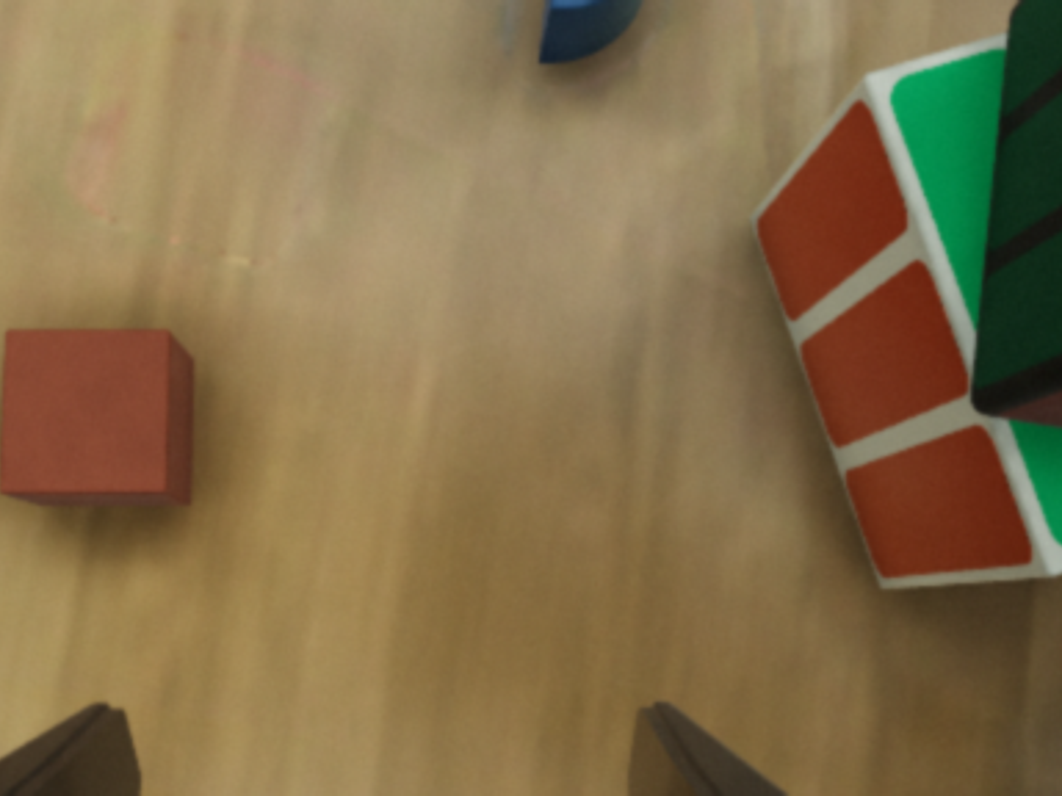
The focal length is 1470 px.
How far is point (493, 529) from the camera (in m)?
0.25
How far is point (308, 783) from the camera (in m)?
0.24
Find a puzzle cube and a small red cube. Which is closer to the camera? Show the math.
Puzzle cube: at (875, 194), depth ~ 19.9 cm
Small red cube: at (73, 421), depth ~ 22.6 cm
Depths: 19.9 < 22.6
Closer to the camera: puzzle cube
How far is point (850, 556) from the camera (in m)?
0.25
